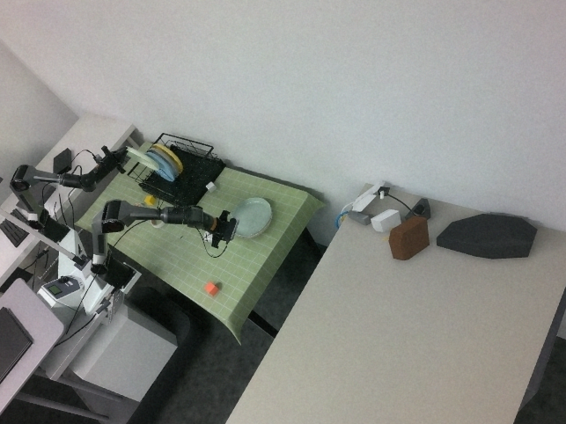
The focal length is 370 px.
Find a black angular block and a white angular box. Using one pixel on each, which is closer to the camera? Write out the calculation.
Black angular block: at (491, 232), depth ~ 95.3 cm
White angular box: at (380, 221), depth ~ 111.2 cm
Comparison: 95.3 < 111.2
Closer: black angular block
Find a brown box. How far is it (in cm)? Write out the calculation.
Location: (400, 244)
Edges: (390, 250), (427, 227)
Span in the image = sqrt((427 - 390)**2 + (250 - 227)**2) = 44 px
Real span ~ 11.5 cm
Depth = focal length * real span / span in the image = 370 * 11.5 / 44 = 96.7 cm
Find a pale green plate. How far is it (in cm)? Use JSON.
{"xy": [252, 214], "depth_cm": 152.1}
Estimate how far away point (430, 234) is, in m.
1.09
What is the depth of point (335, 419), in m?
0.95
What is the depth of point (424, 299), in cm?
100.9
